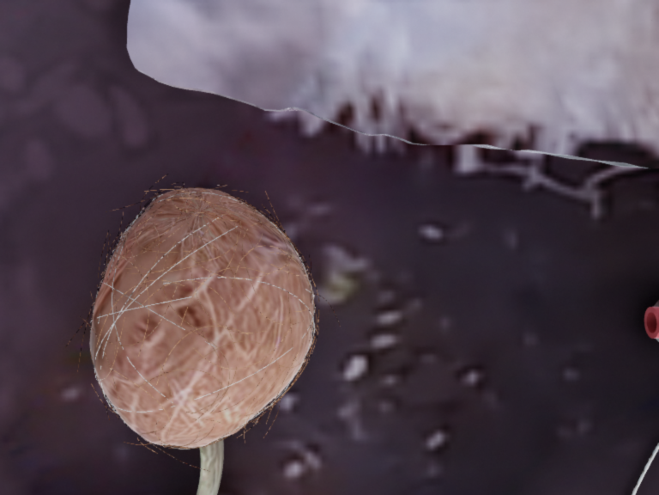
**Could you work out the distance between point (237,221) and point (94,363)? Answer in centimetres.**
6.2 cm

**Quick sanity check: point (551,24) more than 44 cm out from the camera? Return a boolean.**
False

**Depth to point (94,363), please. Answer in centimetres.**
20.7 cm

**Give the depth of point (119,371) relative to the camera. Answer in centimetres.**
19.7 cm

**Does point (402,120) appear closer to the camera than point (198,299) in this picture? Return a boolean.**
False

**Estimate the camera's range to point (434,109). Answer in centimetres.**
26.1 cm

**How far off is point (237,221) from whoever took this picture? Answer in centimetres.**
21.1 cm

